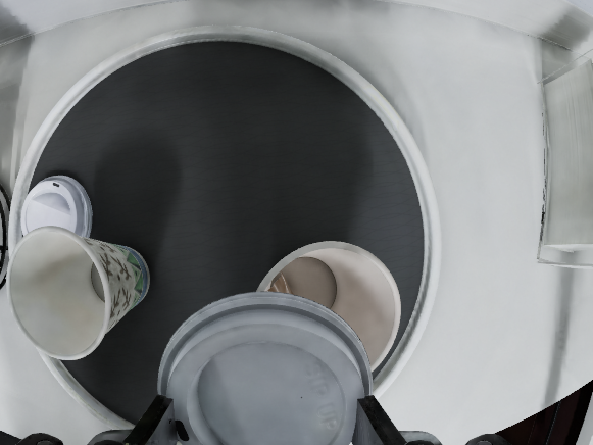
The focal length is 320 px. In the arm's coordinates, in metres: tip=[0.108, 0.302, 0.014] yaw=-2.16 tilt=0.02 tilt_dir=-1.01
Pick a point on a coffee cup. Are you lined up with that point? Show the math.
Coffee cup: pixel (71, 322)
Spot straight below the gripper: (264, 363)
Error right in the picture: about -0.154 m
Error up in the picture: about 0.000 m
Picture right, in the arm's axes = (cos(yaw), sin(yaw)) = (cos(-2.16), sin(-2.16)) = (-0.556, -0.831)
Picture up, in the arm's axes = (-sin(yaw), cos(yaw)) = (0.831, -0.556)
Move = error right * picture right + error up * picture up = -0.154 * (-0.556, -0.831) + 0.000 * (0.831, -0.556) = (0.086, 0.128) m
Goal = tip + move = (0.108, 0.302) + (0.086, 0.128) = (0.194, 0.430) m
Distance to move = sqrt(0.086^2 + 0.128^2) = 0.154 m
Lined up (within 0.02 m)? 0.154 >= 0.02, so no
